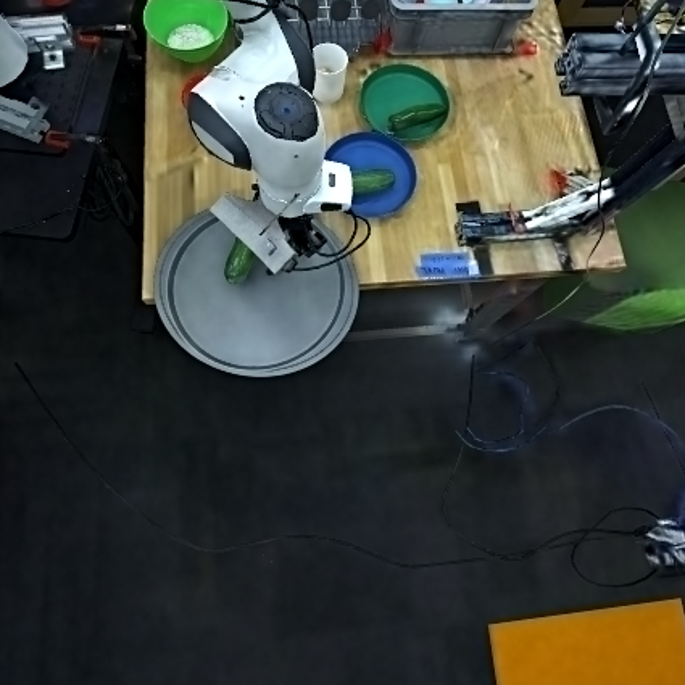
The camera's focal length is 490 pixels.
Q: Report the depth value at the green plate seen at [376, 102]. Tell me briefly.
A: 990 millimeters.
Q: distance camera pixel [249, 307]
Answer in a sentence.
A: It's 871 millimeters away.
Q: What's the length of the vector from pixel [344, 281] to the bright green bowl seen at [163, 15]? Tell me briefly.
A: Estimated: 656 millimeters.
